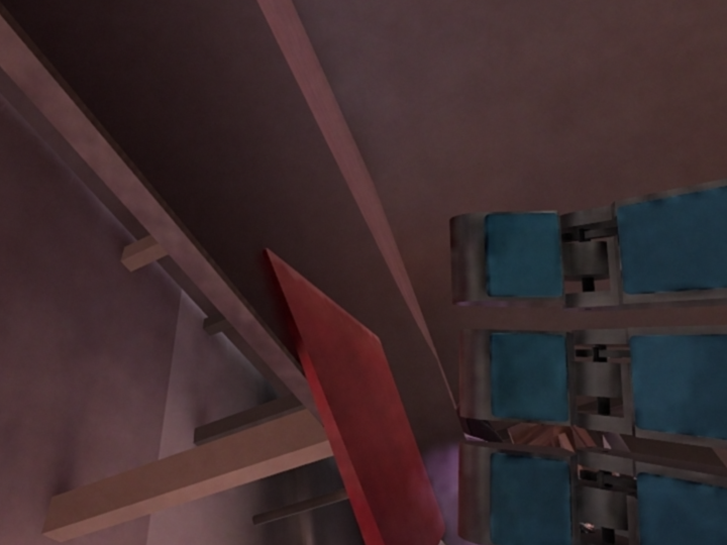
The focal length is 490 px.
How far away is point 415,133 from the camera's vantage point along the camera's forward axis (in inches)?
60.17

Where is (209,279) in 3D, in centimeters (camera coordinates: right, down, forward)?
(-5.0, 0.2, 15.3)

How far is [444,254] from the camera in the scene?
6.185ft

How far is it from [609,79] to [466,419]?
4.054 feet

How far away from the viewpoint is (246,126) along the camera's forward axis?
0.446ft

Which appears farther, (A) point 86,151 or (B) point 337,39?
(B) point 337,39

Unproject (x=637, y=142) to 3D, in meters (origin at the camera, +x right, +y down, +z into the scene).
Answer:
(0.856, -0.415, 1.713)

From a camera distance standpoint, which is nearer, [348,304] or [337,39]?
[348,304]

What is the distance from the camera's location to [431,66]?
4.595ft

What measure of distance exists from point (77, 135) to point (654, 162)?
1.979 metres

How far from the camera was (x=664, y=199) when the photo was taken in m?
0.126

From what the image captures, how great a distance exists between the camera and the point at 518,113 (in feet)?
5.099

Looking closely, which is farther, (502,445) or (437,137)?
(437,137)

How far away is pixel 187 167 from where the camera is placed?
8.2 cm

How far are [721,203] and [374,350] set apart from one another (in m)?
0.107

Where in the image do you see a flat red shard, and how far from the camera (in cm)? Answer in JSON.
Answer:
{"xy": [373, 406], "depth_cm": 13.9}

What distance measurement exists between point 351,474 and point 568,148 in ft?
5.768

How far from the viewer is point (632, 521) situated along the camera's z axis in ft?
0.423
